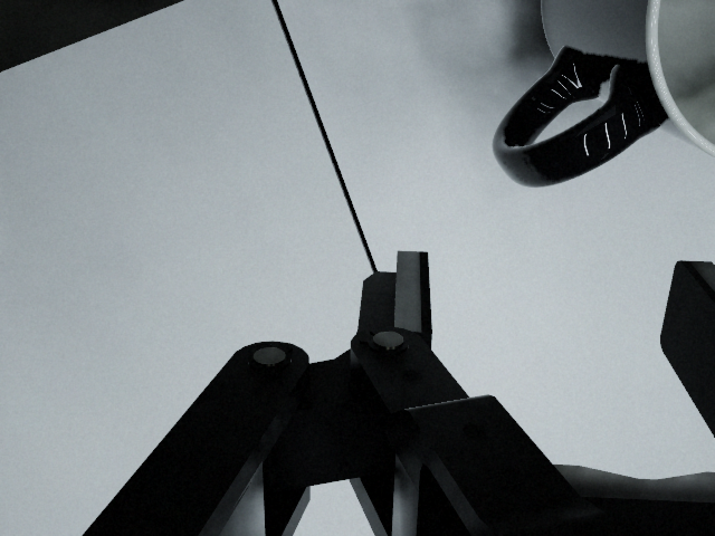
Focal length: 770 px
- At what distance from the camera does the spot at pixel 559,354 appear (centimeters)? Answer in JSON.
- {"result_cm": 32.7}
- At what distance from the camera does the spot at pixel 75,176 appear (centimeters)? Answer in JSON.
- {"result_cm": 28.7}
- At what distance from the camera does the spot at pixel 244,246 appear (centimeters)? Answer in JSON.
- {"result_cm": 30.1}
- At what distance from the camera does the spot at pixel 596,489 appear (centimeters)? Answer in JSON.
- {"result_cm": 9.5}
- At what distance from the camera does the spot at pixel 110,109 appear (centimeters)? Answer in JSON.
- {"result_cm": 27.9}
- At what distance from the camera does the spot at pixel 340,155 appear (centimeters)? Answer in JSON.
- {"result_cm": 29.0}
